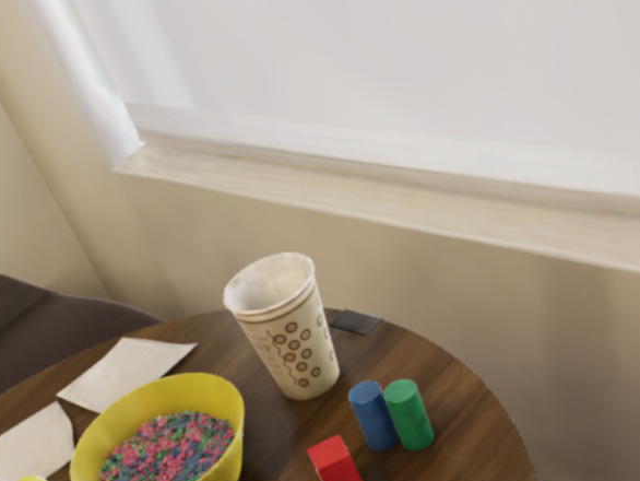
- i wonder if the paper cup near x=300, y=342 is wider than 30 millimeters
= Yes.
- What's the span of the paper cup near x=300, y=342 along its longest direction in millimetres? Leave out the unit.
= 142
- closer to camera: the napkin near x=114, y=370 or the green block near x=400, y=410?
= green block
